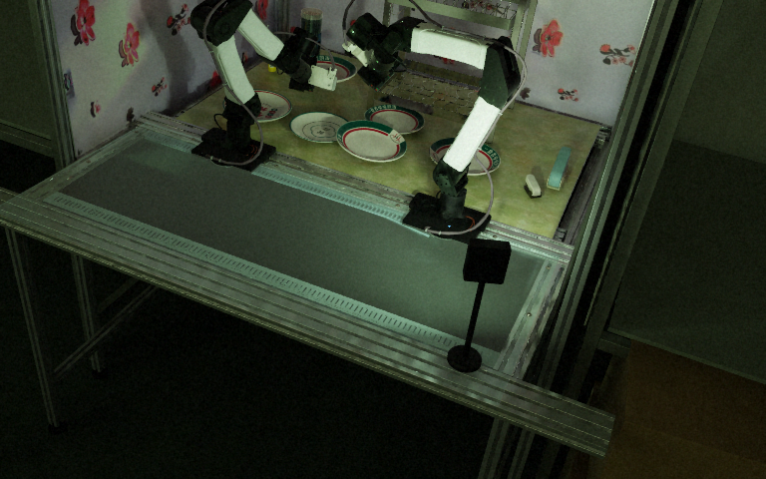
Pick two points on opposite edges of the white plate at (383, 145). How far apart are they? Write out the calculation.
Physical size ≈ 19.8 cm
Opposite edges: (336, 132), (405, 149)
Size in pixels = √((405 − 336)² + (149 − 132)²) = 71 px
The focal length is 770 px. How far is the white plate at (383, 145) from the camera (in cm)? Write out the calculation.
Depth = focal length × physical size / size in pixels = 770 × 19.8 / 71 = 214.7 cm
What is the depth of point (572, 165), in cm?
219.4
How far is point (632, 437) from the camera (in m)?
1.449
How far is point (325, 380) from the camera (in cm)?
248.1
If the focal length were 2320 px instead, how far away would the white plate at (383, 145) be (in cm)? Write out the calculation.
Depth = focal length × physical size / size in pixels = 2320 × 19.8 / 71 = 647.0 cm
